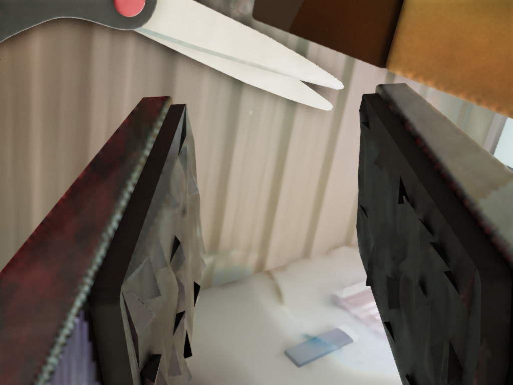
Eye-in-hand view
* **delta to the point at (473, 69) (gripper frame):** Right 78 millimetres / down 17 millimetres / forward 138 millimetres.
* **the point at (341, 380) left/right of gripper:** Right.
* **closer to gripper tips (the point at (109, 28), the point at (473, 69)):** The point at (109, 28).
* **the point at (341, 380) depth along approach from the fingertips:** 197 millimetres.
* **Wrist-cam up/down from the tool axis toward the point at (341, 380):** Down.
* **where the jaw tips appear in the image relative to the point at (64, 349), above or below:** Above.
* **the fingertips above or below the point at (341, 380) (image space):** Above.
